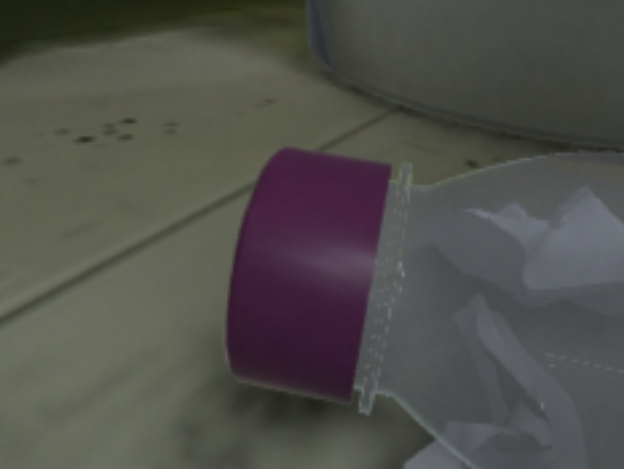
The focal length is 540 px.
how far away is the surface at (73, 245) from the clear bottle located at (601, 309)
13 cm
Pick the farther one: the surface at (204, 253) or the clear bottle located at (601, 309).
The surface at (204, 253) lies farther out.
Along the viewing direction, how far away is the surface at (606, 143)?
Close to 22 cm.
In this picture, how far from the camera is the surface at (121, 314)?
Estimated at 12 cm.
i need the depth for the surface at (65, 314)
About 12 cm from the camera.
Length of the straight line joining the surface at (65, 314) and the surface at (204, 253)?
Looks like 4 cm.
